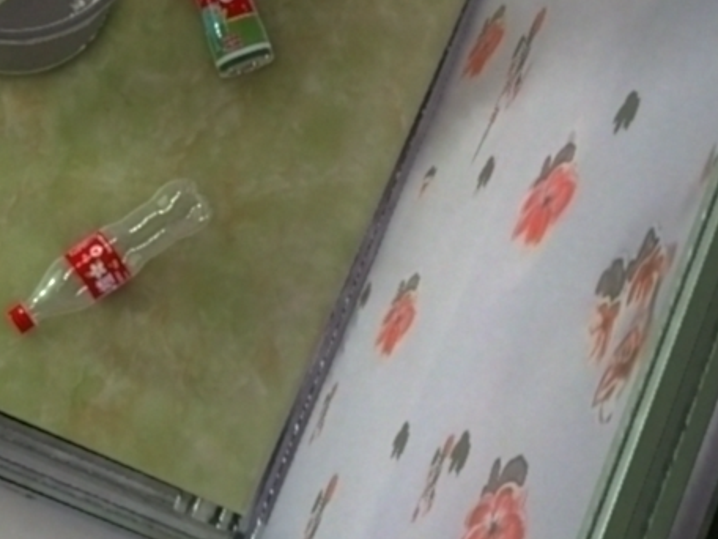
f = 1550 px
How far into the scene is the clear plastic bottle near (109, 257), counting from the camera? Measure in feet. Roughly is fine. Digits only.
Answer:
5
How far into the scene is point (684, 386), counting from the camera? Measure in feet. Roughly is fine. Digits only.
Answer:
2
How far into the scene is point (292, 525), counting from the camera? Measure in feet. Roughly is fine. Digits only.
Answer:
5
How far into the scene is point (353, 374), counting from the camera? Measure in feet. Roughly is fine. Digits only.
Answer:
5
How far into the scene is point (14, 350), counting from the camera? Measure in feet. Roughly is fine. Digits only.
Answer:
5
